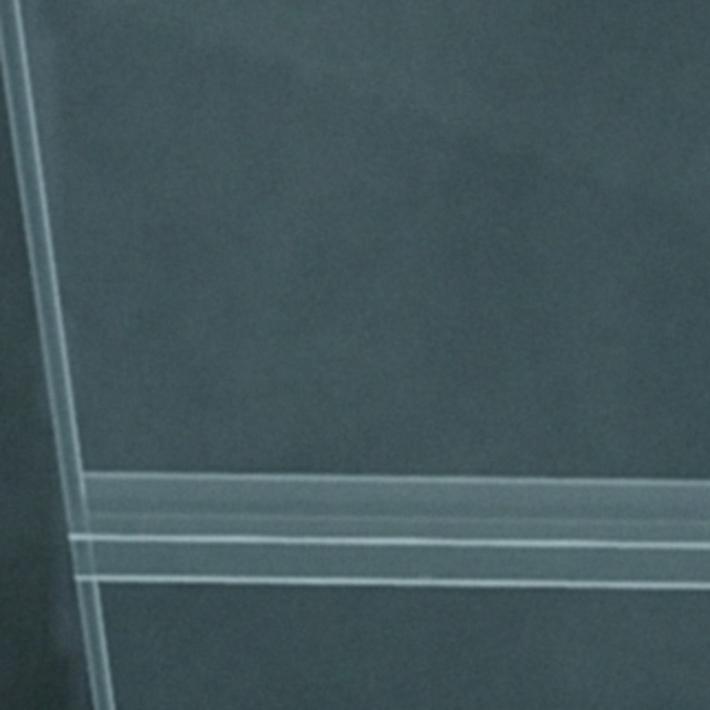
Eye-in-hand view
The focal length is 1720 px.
distance camera the point at (12, 283) 11.0 centimeters.
Work out how far the clear long divider at (490, 76) is from the camera's viewpoint. 9.7 centimeters.
does the camera sit more than 6.6 centimeters from the point at (47, 450)
True or false? True.
So how far away from us is the point at (1, 349) in this picture? 11.3 centimeters.
How far does the camera sit from the point at (73, 702)? 12.9 centimeters.
Quick check: how far is the clear long divider at (490, 76) from the point at (73, 702)? 6.0 centimeters.
